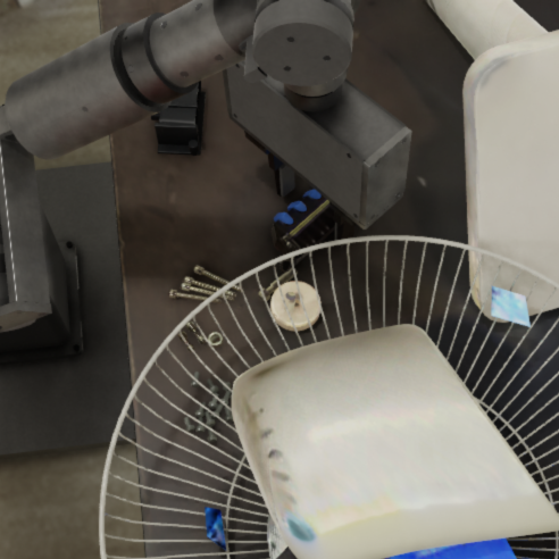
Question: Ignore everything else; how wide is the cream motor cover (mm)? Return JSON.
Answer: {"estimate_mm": 174}

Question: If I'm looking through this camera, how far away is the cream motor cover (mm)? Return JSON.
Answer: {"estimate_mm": 776}

